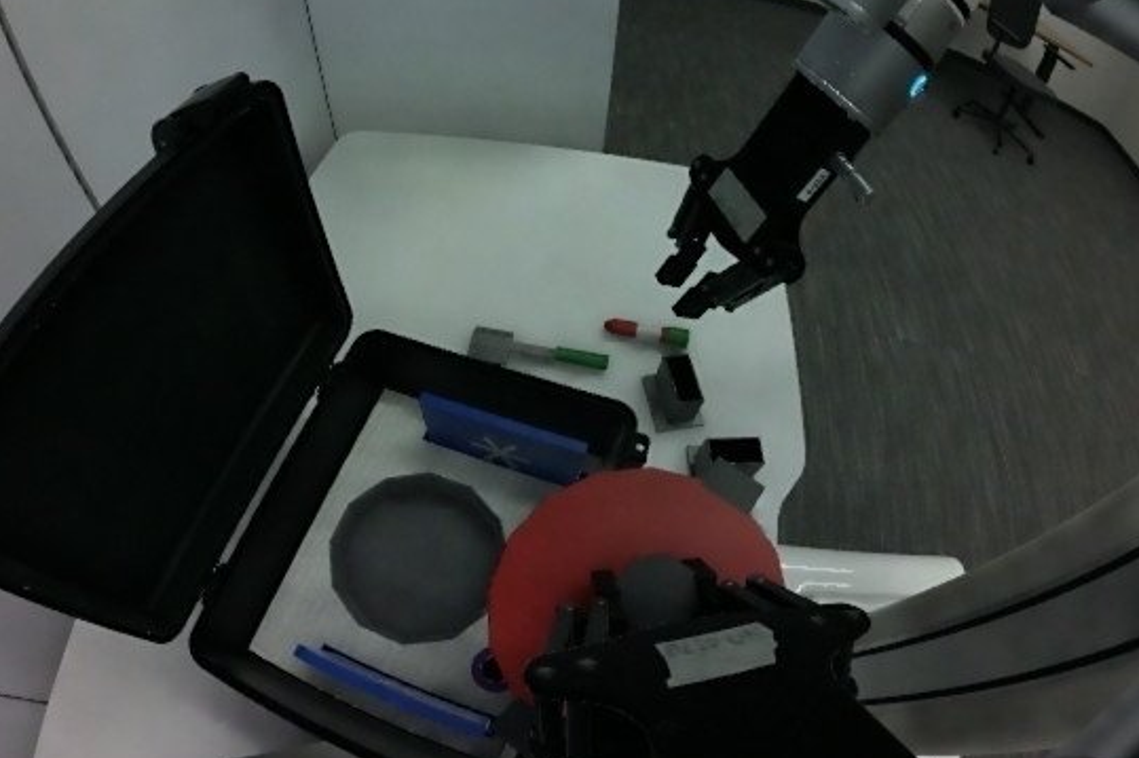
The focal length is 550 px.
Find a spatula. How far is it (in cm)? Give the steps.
Pixel: (495, 349)
Endpoints: (471, 341), (606, 368)
Span in the image = sqrt((606 - 471)^2 + (368 - 341)^2) = 138 px
True span ≈ 12.8 cm
Distance = focal length * true span / span in the image = 550 * 12.8 / 138 = 51.0 cm
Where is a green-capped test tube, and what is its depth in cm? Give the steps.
Pixel: (624, 328)
Endpoints: (604, 325), (688, 339)
Span in the image = sqrt((688 - 604)^2 + (339 - 325)^2) = 85 px
True span ≈ 8.3 cm
Distance = focal length * true span / span in the image = 550 * 8.3 / 85 = 53.7 cm
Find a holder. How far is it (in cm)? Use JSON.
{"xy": [679, 383], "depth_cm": 48.5}
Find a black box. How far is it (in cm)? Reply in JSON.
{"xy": [127, 357], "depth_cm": 23.5}
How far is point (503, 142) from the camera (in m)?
0.742
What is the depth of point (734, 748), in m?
0.071
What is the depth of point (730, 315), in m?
0.545
